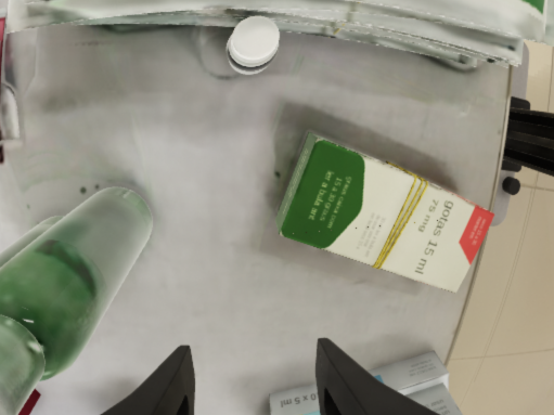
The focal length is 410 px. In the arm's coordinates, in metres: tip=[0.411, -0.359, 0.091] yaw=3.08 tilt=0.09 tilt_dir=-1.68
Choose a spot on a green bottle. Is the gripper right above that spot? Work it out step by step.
Green bottle: at (63, 286)
Spot straight below the gripper: (247, 214)
Offset right in the picture ≈ -0.063 m
Offset up in the picture ≈ 0.016 m, after correcting for the viewing angle (in raw pixels, the point is below the landing spot)
Picture right, in the arm's axes = (cos(yaw), sin(yaw)) = (cos(3.08), sin(3.08)) = (-0.998, 0.062)
Picture up, in the arm's axes = (-sin(yaw), cos(yaw)) = (-0.062, -0.998)
Move = offset right · picture right + offset up · picture up = -0.063 · (-0.998, 0.062) + 0.016 · (-0.062, -0.998) = (0.062, -0.020) m
Goal = tip + move = (0.411, -0.359) + (0.062, -0.020) = (0.473, -0.379) m
Length of the move = √(0.062² + (-0.020)²) = 0.065 m
Lined up (within 0.02 m)? 0.065 ≥ 0.02, so no
